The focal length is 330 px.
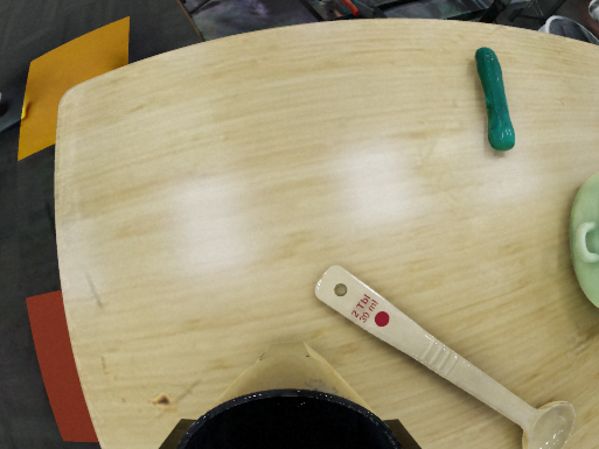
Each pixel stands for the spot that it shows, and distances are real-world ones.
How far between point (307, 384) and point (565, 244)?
0.296 metres

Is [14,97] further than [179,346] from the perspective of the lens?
Yes

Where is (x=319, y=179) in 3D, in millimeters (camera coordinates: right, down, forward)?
(15, -34, 242)

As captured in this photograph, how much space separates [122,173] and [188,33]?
1.290m

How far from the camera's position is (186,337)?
21.8cm

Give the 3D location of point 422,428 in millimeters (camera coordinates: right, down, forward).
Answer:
(99, 159, 211)

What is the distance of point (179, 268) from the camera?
226 mm

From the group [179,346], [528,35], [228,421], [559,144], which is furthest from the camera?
[528,35]

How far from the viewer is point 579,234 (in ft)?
0.653

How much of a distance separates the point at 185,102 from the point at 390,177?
17.8 centimetres

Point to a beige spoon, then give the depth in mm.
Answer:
[412,341], 210 mm

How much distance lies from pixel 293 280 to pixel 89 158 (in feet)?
0.665

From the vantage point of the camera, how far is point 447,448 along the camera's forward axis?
0.207 m

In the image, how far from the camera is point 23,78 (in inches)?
45.28

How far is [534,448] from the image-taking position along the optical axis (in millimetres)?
201

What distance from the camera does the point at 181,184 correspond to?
0.778 ft

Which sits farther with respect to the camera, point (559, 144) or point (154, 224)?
point (559, 144)

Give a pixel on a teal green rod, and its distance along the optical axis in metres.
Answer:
(495, 85), 0.241 metres

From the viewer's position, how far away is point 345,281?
0.222 metres
